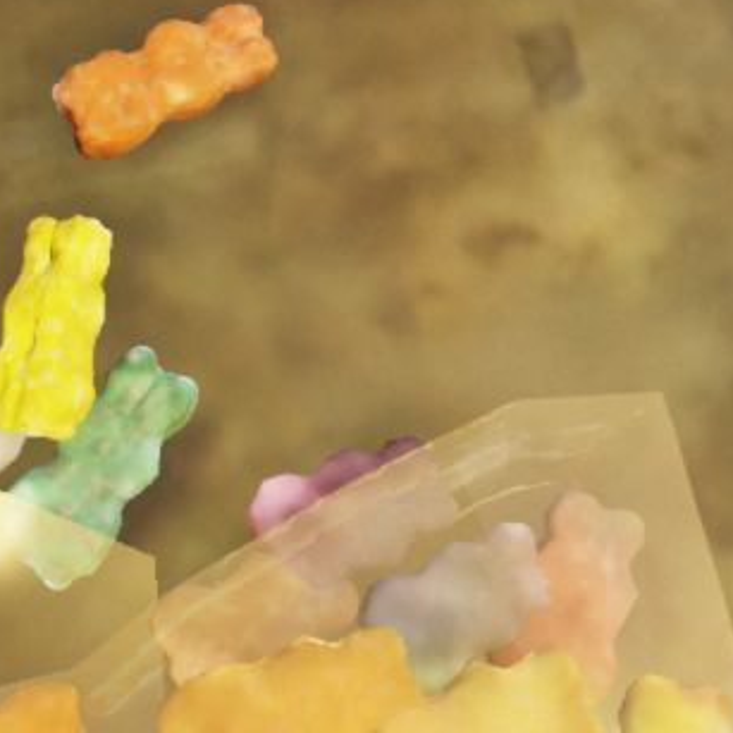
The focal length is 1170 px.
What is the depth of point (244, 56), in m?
0.153
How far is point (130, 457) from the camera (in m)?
0.140
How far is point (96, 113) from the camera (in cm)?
15.0
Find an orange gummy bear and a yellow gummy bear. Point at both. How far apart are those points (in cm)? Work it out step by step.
Orange gummy bear: pixel (201, 60), depth ≈ 15.2 cm
Yellow gummy bear: pixel (65, 309), depth ≈ 13.9 cm
Offset in the image plane ≈ 3.5 cm
Depth offset = 15.2 − 13.9 = 1.3 cm
Straight-line distance = √(offset in the image plane² + depth offset²) = √(3.5² + 1.3²) = 3.7 cm
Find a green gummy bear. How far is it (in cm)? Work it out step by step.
Location: (132, 397)
Edges: (60, 515), (169, 372)
Size in the image = √((169 − 60)² + (515 − 372)²) = 180 px
Real size ≈ 2.1 cm
Distance = focal length × real size / size in the image = 1170 × 2.1 / 180 = 13.7 cm
